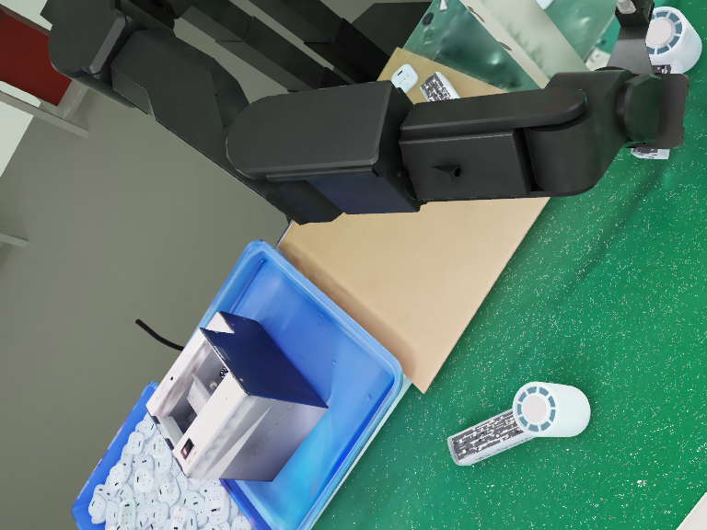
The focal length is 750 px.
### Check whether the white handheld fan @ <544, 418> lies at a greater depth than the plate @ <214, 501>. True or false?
false

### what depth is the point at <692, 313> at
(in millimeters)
719 millimetres

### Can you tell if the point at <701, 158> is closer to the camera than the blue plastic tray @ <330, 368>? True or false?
true

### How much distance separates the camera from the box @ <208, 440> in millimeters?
829 millimetres

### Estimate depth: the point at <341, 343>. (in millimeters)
932 millimetres

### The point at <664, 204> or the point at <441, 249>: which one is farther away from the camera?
the point at <441, 249>

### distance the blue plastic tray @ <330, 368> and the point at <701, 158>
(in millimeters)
480 millimetres

